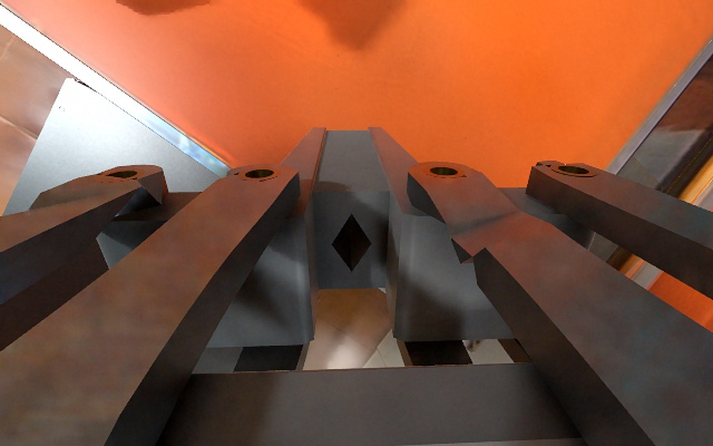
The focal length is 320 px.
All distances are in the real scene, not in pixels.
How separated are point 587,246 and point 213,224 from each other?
0.169 ft

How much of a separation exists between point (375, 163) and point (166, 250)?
51 mm

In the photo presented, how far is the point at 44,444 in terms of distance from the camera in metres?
0.013

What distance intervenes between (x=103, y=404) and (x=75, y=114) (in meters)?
0.829

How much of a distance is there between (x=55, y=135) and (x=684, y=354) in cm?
86.4

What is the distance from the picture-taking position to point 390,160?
0.229 ft

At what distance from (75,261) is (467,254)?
554 millimetres

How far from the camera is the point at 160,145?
2.121 ft

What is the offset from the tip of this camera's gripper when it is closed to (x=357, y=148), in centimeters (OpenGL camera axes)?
(0.3, -0.1, 2.5)

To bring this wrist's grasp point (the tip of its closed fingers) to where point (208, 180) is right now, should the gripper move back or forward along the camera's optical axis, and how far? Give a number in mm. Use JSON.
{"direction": "forward", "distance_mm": 564}

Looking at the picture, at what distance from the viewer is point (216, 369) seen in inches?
29.33

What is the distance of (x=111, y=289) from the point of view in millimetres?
23

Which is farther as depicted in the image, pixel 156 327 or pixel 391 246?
pixel 391 246

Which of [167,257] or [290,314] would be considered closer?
[167,257]

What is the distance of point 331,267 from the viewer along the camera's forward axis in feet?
0.205

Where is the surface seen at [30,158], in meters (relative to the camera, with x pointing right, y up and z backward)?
(-0.628, 0.123, -0.616)

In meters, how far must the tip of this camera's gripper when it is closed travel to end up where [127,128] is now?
0.711

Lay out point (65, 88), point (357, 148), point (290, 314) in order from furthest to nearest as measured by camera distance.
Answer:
point (65, 88) > point (357, 148) > point (290, 314)

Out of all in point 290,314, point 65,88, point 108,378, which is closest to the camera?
point 108,378

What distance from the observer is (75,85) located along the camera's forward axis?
0.607 metres

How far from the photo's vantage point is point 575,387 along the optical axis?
0.018 meters

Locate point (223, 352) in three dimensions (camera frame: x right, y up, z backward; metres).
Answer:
(-0.308, -0.300, -0.741)

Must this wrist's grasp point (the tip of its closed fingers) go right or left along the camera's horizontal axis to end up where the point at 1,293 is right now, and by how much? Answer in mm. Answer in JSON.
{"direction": "left", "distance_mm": 27}

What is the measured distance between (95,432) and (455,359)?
48 millimetres

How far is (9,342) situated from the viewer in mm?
279

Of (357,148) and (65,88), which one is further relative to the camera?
(65,88)

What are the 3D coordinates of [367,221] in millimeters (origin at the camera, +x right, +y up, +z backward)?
(2, 0, -58)
